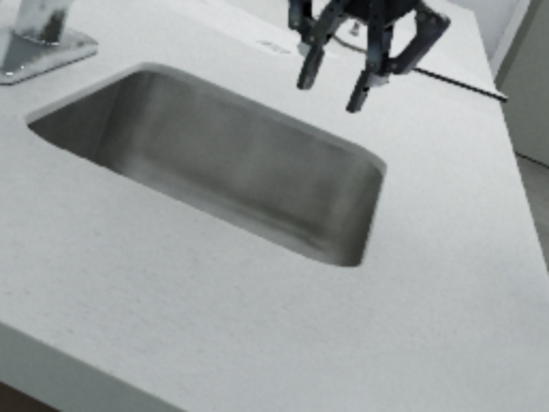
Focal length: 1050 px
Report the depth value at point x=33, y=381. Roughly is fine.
Its depth is about 48 cm.
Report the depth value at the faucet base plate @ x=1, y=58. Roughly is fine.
Its depth is about 82 cm.
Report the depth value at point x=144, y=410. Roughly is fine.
Its depth is about 47 cm.
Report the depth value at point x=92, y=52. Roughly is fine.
Its depth is about 99 cm.
